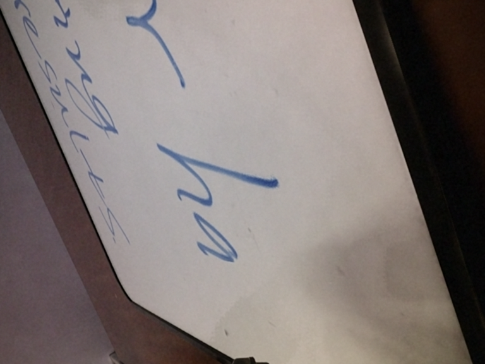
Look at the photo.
Q: Find the offset of the surface at column 130, row 84 from the fingertip point, expressed in the gripper frame.
A. right 43 millimeters, down 41 millimeters, forward 95 millimeters B. left 43 millimeters, up 41 millimeters, forward 95 millimeters C. left 43 millimeters, down 41 millimeters, forward 95 millimeters D. right 43 millimeters, up 41 millimeters, forward 95 millimeters
A: B.
Q: How much space is there between your fingertips and the surface at column 439, row 3?
A. 44 millimeters B. 83 millimeters
A: B.
Q: how far to strafe and how far to raise or lower to aim at the surface at column 383, row 237
A. left 26 millimeters, down 35 millimeters B. right 26 millimeters, down 35 millimeters C. left 26 millimeters, up 35 millimeters D. right 26 millimeters, up 35 millimeters
A: D.
Q: Along the gripper's forward direction, how far do the fingertips have left to the surface at column 383, row 237?
A: 6 millimeters
